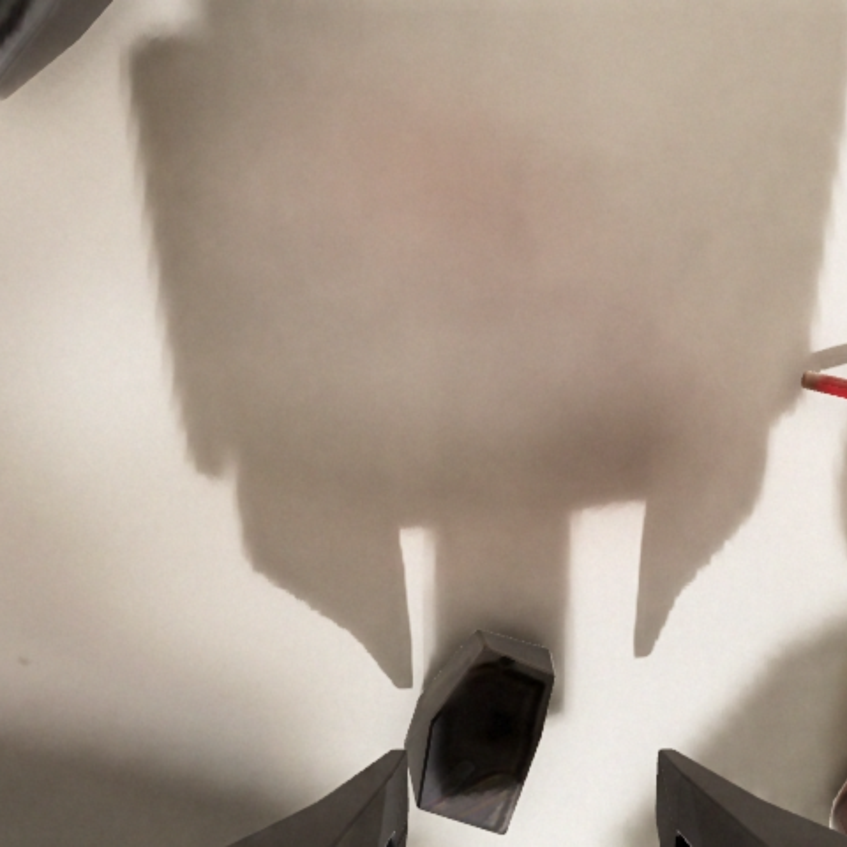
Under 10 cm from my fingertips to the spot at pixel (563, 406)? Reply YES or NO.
YES
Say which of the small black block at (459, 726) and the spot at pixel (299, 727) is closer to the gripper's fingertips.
small black block at (459, 726)
